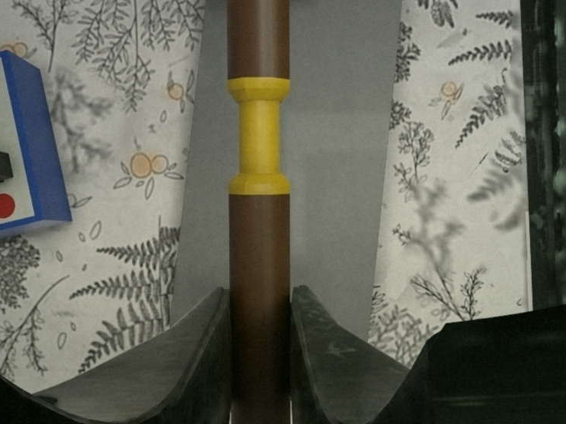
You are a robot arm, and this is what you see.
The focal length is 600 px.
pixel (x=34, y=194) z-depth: 28.1 cm
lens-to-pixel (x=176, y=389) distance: 6.1 cm
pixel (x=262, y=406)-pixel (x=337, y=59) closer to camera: pixel (x=262, y=406)
